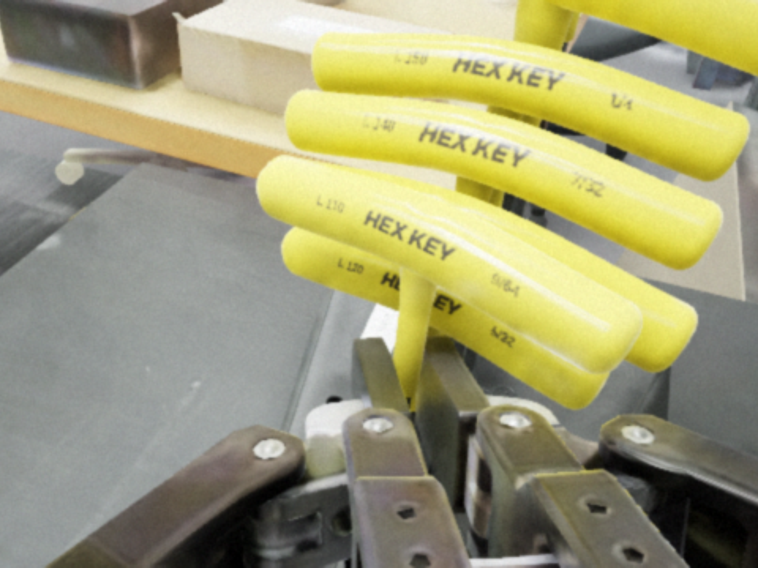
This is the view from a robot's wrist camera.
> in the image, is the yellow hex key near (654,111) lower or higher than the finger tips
higher
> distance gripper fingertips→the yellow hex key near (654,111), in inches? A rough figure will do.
3 inches
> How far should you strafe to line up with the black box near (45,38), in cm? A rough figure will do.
left: 18 centimetres
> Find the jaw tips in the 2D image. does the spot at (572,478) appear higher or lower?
lower
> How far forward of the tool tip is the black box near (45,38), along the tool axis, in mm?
390 millimetres
